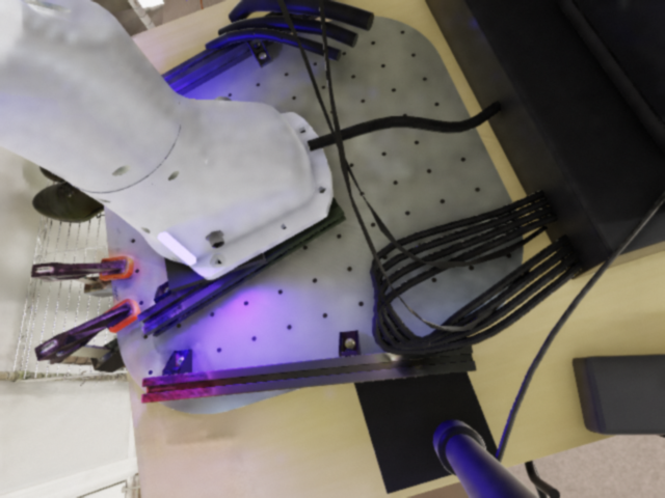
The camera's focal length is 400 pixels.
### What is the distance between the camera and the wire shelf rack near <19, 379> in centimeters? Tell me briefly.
Depth: 99.5 cm.

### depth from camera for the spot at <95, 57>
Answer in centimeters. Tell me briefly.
Roughly 22.5 cm.

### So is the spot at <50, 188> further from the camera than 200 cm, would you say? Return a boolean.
false

